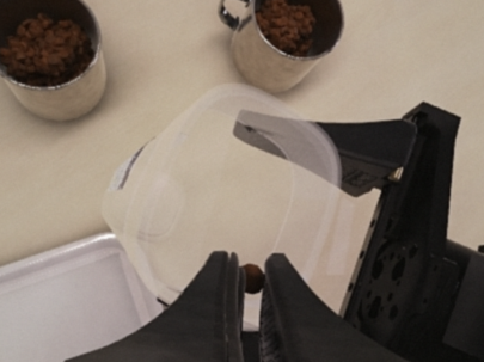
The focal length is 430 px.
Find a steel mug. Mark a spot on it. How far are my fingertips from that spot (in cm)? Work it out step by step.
Where the fingertips would meet: at (249, 282), depth ~ 12.1 cm
Steel mug: at (258, 53), depth ~ 36.1 cm
Forward = object depth - fingertip depth = 36.1 - 12.1 = 24.0 cm
Right of the fingertips ~ 2.4 cm
Down from the fingertips ~ -14.3 cm
Total distance = sqrt(forward**2 + right**2 + down**2) = sqrt(24.0**2 + 2.4**2 + (-14.3)**2) = 28.0 cm
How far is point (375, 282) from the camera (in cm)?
19.3
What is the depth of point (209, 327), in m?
0.074
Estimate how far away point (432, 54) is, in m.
0.465
